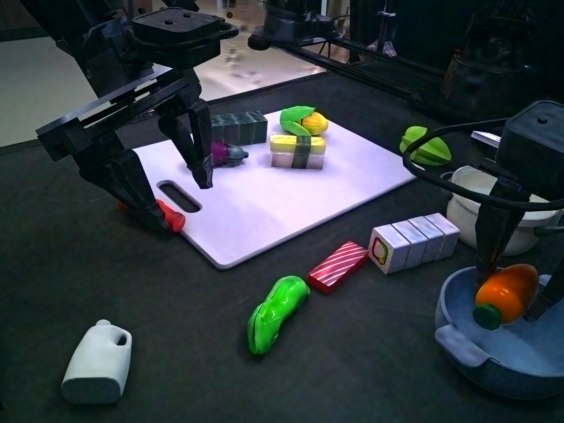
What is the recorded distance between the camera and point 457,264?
1.713ft

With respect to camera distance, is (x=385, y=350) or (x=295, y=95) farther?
(x=295, y=95)

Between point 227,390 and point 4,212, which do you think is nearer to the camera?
point 227,390

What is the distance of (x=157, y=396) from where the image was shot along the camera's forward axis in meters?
0.360

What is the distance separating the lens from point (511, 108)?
2.776 feet

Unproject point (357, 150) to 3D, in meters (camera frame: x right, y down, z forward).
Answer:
(0.115, -0.093, 0.716)

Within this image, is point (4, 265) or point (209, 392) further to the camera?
point (4, 265)

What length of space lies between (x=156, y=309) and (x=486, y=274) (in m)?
0.286

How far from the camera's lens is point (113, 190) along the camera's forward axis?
1.258 feet

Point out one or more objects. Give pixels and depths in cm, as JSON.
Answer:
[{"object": "white segmented block", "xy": [443, 249], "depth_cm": 51.5}, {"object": "white container", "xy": [84, 377], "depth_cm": 33.4}, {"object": "green vegetable", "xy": [284, 299], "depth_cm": 41.2}, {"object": "yellow sushi", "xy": [301, 155], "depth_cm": 63.8}, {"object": "dark green sushi", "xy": [247, 122], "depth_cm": 67.7}]

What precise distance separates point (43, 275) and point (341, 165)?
0.403 m

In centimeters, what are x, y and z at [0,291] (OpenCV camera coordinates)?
(-25.7, 7.3, 43.4)

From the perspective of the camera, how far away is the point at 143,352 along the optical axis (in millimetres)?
392

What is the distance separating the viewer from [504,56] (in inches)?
31.93

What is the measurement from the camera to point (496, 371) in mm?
352

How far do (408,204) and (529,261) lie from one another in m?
0.156

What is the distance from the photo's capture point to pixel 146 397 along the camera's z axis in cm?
35.9

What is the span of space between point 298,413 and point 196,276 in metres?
0.173
